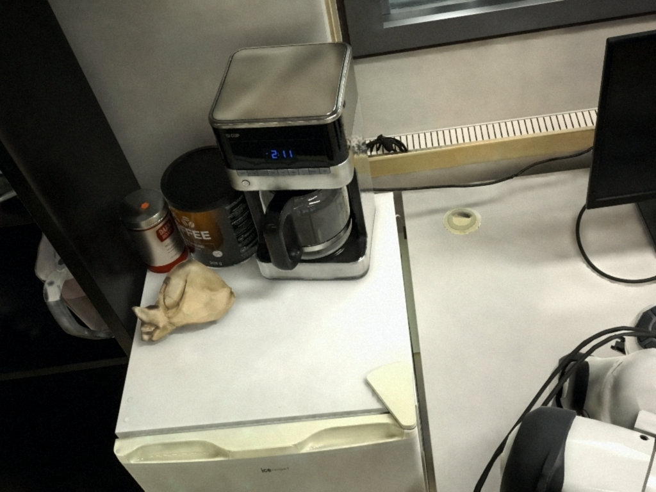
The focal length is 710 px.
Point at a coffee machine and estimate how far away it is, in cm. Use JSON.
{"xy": [316, 125], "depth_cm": 100.4}
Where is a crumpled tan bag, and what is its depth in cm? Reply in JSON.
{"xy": [185, 297], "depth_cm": 122.0}
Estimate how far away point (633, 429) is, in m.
0.61
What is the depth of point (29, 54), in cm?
104.1
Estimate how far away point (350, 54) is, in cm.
109.9
